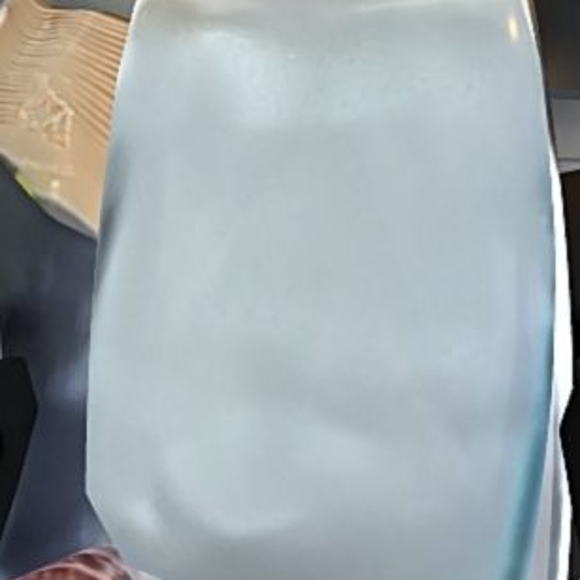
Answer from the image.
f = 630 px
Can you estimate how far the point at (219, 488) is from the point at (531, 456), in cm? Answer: 4.9 cm.
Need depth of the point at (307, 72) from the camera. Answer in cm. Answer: 11.6 cm.
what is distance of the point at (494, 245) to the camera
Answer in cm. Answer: 10.1 cm.
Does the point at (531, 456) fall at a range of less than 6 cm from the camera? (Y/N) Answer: N.
